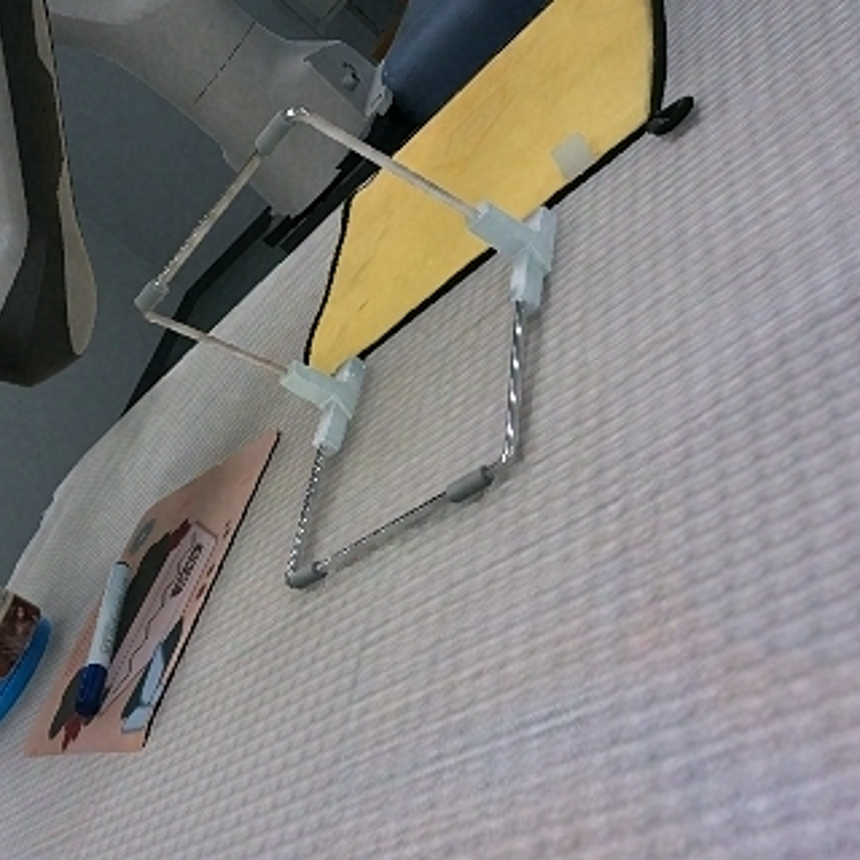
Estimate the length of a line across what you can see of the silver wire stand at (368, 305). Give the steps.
Physical size ≈ 17.0 cm
Edges: (269, 123), (472, 495)
Size in pixels = √((472 - 269)² + (495 - 123)²) = 424 px
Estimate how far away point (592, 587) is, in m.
0.296
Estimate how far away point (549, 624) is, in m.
0.301
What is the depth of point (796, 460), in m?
0.261
